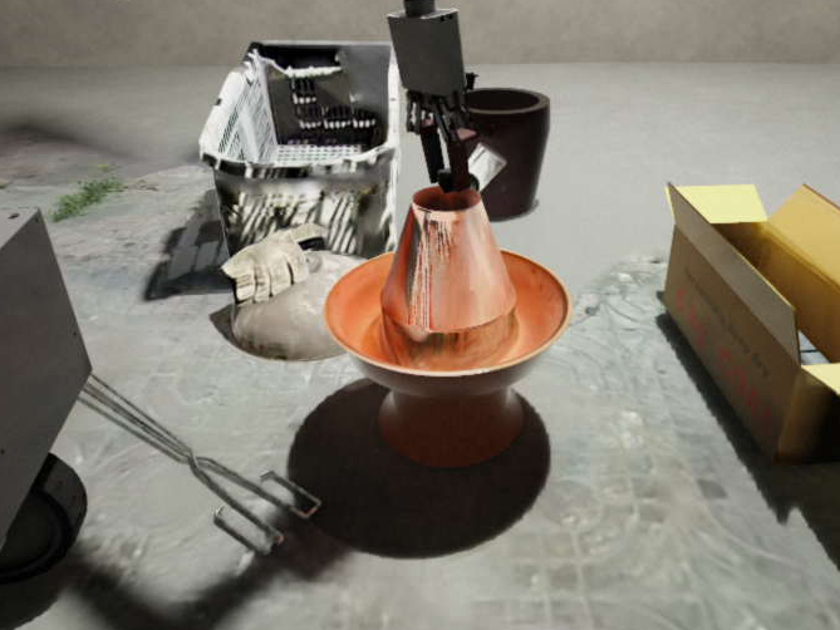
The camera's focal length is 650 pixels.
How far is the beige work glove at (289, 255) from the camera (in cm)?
113.8
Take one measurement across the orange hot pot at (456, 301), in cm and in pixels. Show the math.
True size ~ 31.1 cm
Edges: (373, 258), (522, 407)
Size in the image = sqrt((522 - 373)**2 + (407 - 258)**2) = 211 px
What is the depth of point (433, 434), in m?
0.863
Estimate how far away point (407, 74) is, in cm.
72.9
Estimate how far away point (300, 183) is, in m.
1.214
